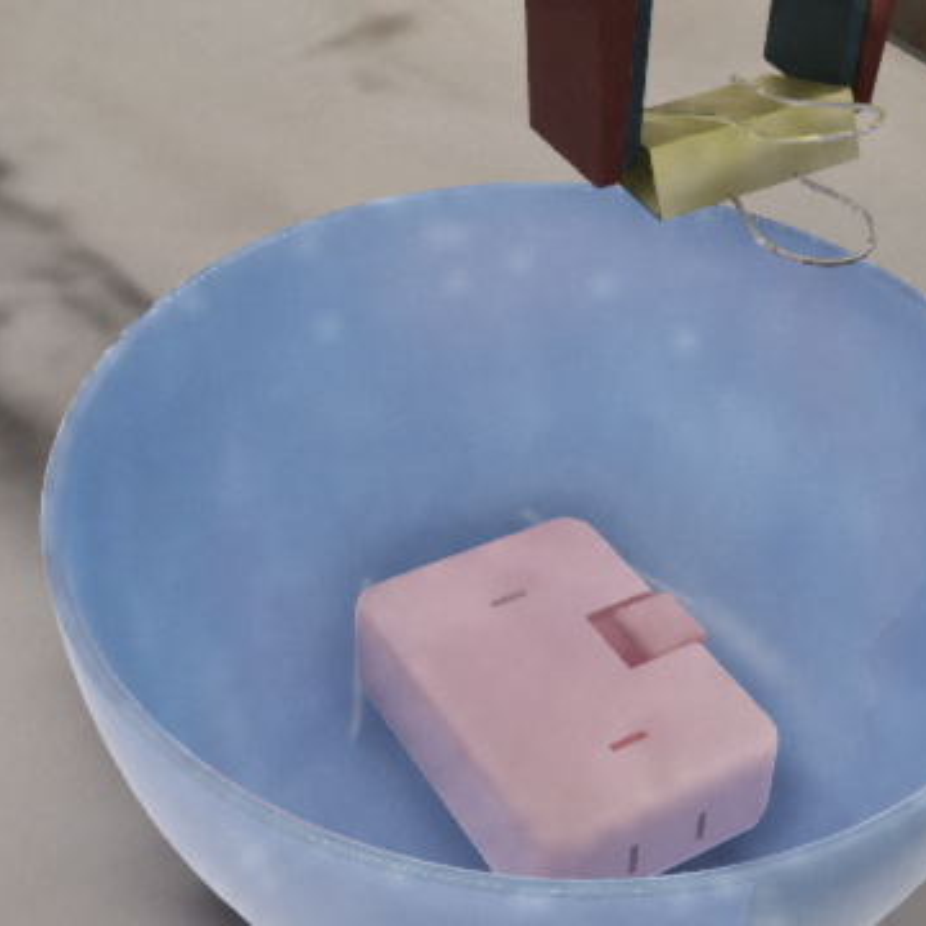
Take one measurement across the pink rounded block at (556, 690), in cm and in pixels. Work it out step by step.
Physical span ≈ 6.6 cm
Opposite edges: (458, 553), (681, 864)
Span in the image = sqrt((681 - 458)^2 + (864 - 553)^2) = 383 px
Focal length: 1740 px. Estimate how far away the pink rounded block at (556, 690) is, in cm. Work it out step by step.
Distance from the camera = focal length * physical span / span in the image = 1740 * 6.6 / 383 = 30.0 cm
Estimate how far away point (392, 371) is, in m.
0.314
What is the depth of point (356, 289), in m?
0.302
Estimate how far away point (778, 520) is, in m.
0.321
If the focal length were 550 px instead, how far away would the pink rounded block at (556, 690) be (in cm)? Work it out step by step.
Distance from the camera = focal length * physical span / span in the image = 550 * 6.6 / 383 = 9.5 cm
